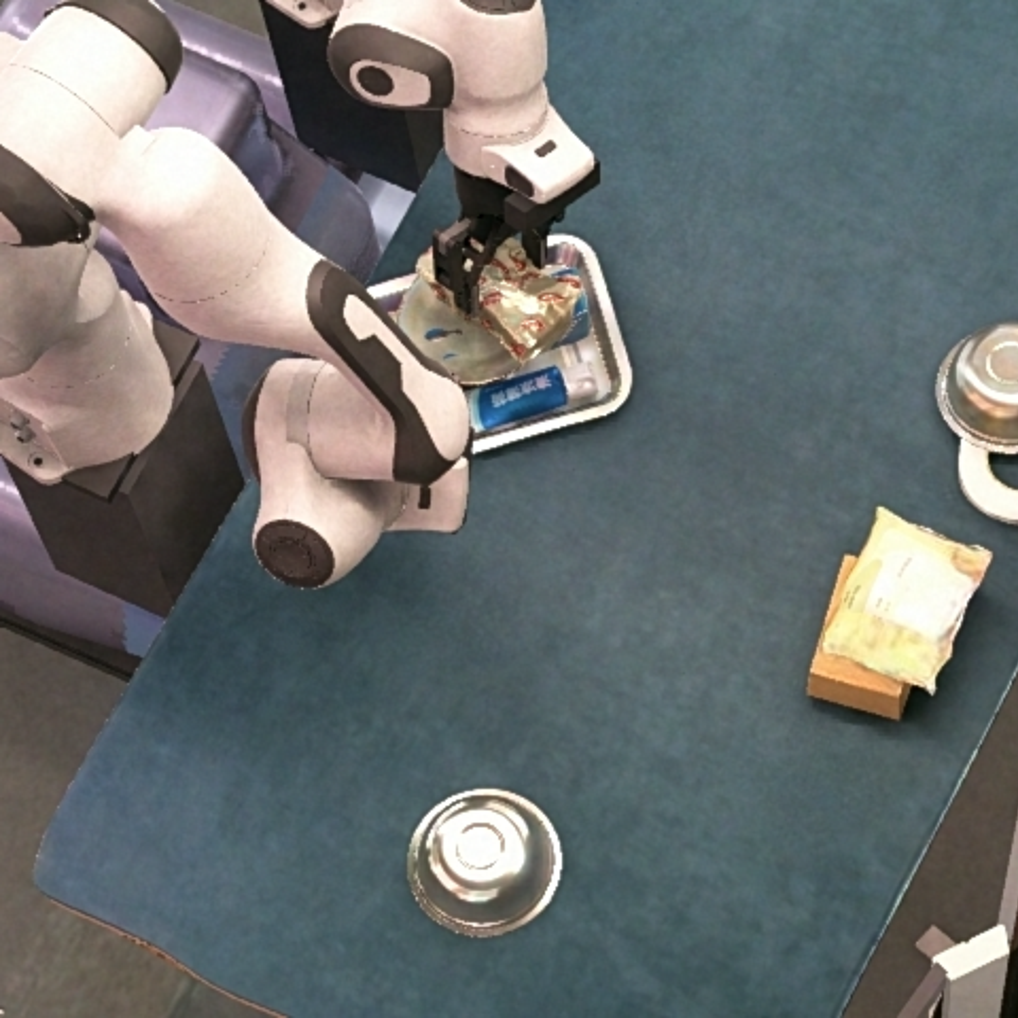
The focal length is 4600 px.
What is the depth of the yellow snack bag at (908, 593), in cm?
410.6
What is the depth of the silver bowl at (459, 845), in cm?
393.9
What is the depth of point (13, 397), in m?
3.998
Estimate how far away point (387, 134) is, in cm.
443.0
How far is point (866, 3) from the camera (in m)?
4.209
